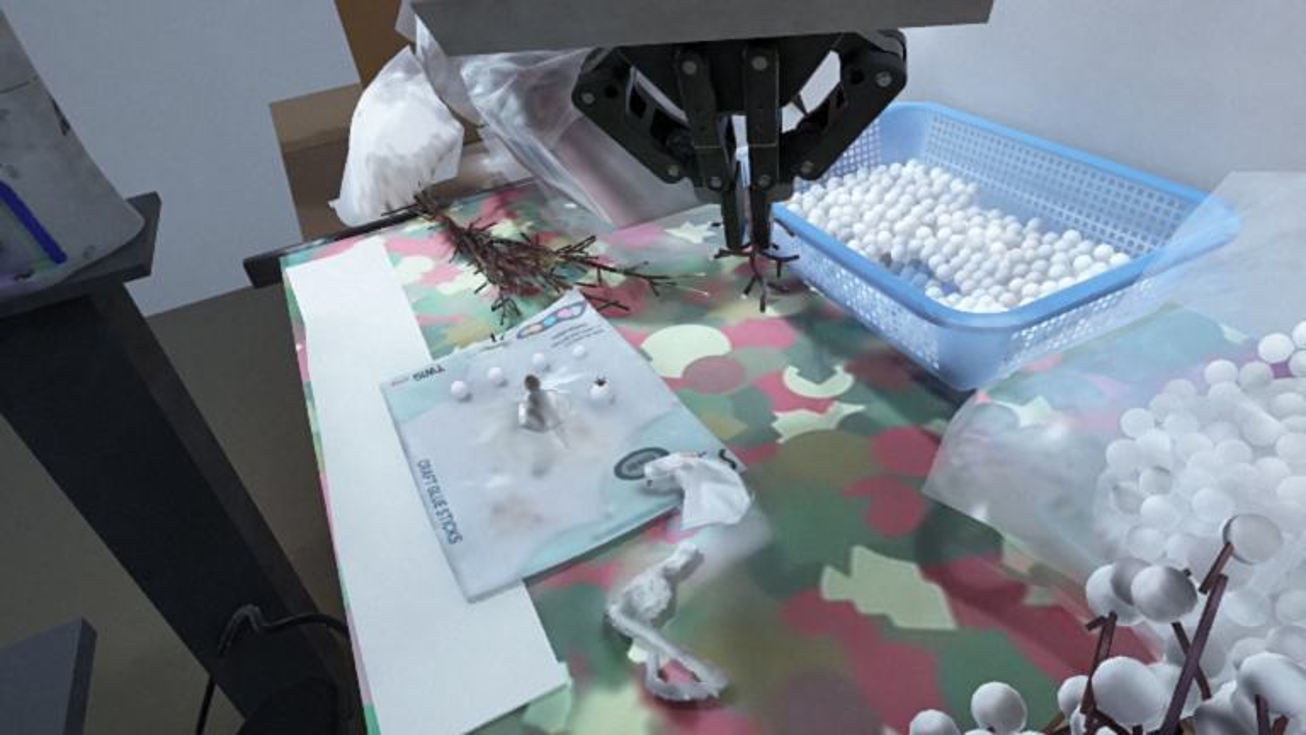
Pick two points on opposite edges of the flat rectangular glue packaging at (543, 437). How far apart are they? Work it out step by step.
Physical size ≈ 14.7 cm
Edges: (420, 497), (663, 380)
Size in the image = √((663 − 420)² + (497 − 380)²) = 270 px
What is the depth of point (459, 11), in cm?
18.1
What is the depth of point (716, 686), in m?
0.284
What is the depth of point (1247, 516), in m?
0.187
